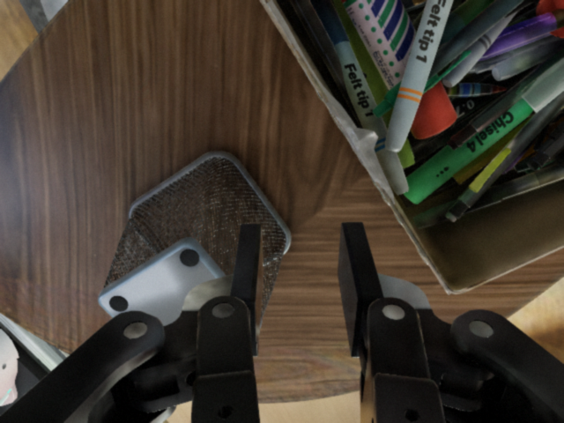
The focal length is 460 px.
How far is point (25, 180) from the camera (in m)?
0.344
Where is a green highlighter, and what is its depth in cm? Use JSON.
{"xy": [441, 162], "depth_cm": 27.6}
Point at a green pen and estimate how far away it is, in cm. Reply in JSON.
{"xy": [459, 45], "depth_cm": 22.4}
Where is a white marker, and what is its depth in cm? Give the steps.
Location: (426, 33)
Endpoints: (405, 70), (428, 77)
Apparent size = √((428 - 405)² + (77 - 70)²) = 24 px
Actual size ≈ 1.1 cm
Depth = focal length × actual size / apparent size = 460 × 1.1 / 24 = 21.1 cm
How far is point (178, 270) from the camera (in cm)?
24.1
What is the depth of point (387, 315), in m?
0.106
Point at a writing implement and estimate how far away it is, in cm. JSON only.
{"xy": [514, 144], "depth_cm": 25.6}
